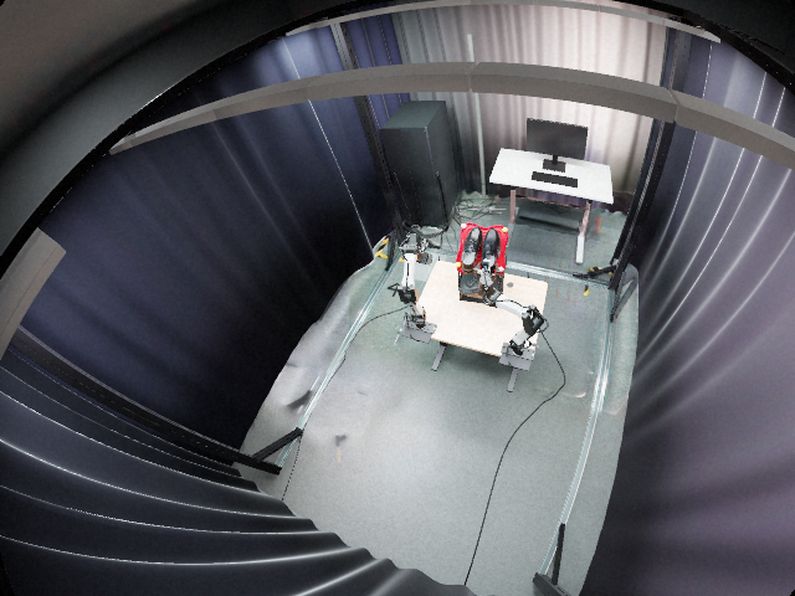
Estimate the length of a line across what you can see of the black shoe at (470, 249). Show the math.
Real size ~ 28.2 cm
Edge pixels: (463, 273), (478, 227)
Size in the image = sqrt((478 - 463)**2 + (273 - 227)**2) = 48 px
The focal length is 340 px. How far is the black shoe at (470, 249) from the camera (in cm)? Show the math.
Distance = focal length * real size / size in the image = 340 * 28.2 / 48 = 199.8 cm
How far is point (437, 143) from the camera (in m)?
2.870
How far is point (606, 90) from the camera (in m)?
0.325
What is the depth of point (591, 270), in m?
2.870
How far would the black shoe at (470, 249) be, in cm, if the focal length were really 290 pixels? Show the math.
Distance = focal length * real size / size in the image = 290 * 28.2 / 48 = 170.4 cm
